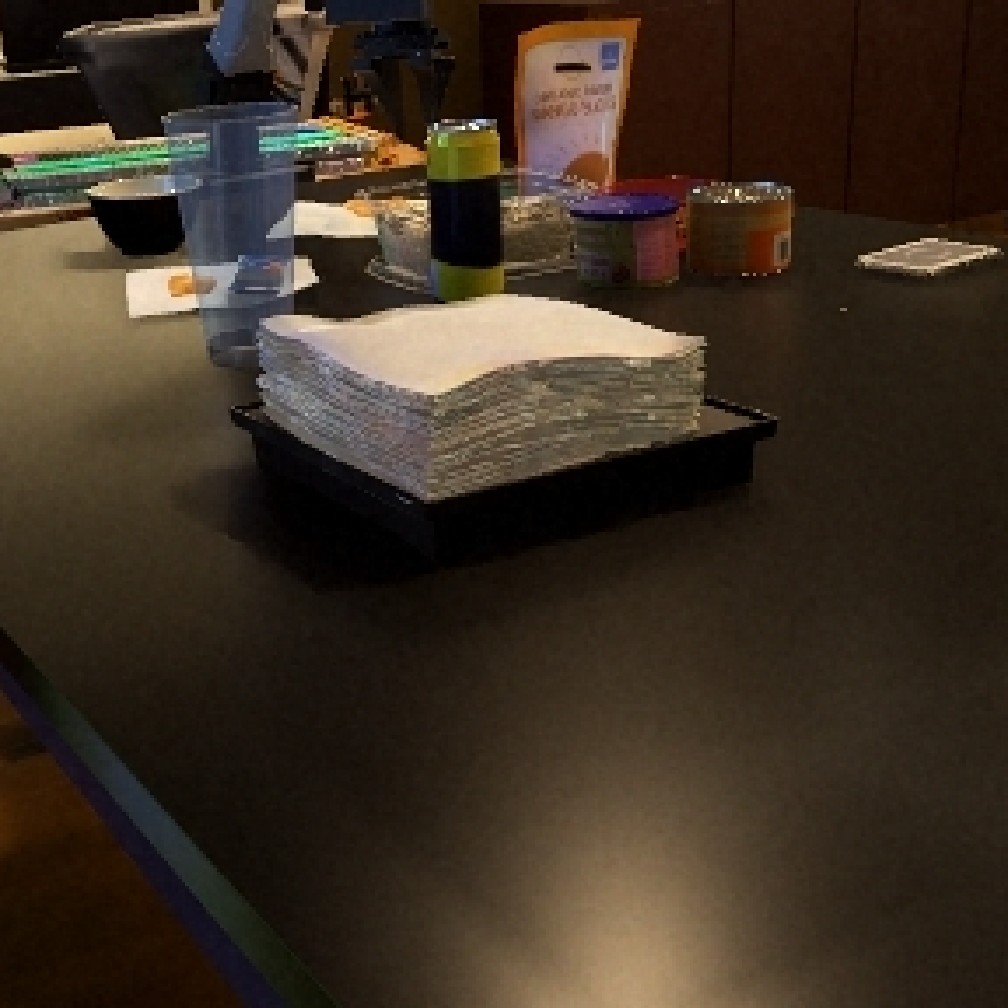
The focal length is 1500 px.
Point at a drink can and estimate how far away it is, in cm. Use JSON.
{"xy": [456, 260], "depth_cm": 115.0}
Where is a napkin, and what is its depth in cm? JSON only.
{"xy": [526, 327], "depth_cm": 79.2}
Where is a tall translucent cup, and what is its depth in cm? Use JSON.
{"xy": [225, 162], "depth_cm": 100.8}
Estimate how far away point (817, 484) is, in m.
0.792
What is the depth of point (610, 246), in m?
1.194
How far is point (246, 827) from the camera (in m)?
0.534
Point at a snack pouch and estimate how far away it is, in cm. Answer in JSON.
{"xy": [586, 92], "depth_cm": 137.7}
